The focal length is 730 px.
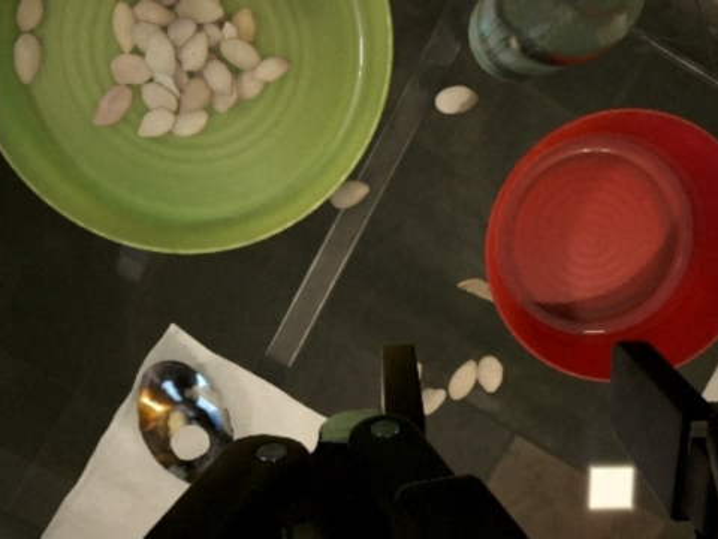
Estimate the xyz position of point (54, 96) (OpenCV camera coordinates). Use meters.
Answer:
(-0.141, -0.080, 0.345)

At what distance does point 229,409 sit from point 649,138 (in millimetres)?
240

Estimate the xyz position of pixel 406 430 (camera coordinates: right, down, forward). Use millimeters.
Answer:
(8, 26, 118)

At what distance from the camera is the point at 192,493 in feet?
0.34

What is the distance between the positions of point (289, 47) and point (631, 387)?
0.804ft

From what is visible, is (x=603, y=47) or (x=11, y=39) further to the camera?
(x=11, y=39)

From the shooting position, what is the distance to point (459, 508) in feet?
0.30

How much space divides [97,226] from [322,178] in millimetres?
104

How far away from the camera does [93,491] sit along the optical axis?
1.234ft

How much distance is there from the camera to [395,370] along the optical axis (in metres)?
0.15

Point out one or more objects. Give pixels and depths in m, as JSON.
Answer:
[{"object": "silver spoon", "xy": [174, 384], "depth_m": 0.354}, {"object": "red bowl", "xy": [555, 247], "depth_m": 0.354}, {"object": "pumpkin seed", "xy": [199, 42], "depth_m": 0.331}, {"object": "green plate", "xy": [326, 98], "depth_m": 0.343}]

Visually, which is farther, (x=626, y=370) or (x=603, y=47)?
(x=603, y=47)

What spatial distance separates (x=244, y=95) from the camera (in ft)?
1.12

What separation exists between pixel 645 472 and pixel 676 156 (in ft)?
0.74

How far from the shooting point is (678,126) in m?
0.30

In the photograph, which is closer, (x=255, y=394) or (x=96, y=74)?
(x=96, y=74)

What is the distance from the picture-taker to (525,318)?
344mm

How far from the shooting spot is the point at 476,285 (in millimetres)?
359
